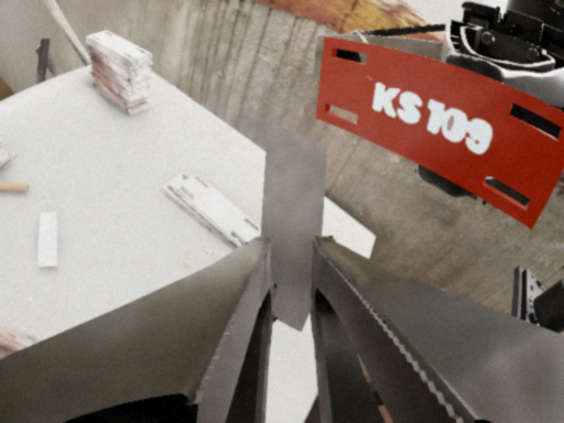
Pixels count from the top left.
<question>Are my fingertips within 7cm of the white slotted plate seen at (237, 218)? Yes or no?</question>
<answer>No.</answer>
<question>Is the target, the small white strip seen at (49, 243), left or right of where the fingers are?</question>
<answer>Left.</answer>
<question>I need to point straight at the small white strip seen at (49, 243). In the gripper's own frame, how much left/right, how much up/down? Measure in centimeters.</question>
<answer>15.5cm left, 3.8cm down.</answer>
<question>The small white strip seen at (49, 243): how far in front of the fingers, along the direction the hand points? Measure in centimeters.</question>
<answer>~6.0cm.</answer>
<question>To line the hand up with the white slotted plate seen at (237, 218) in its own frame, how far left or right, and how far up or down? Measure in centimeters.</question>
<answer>3.8cm left, 5.8cm down.</answer>
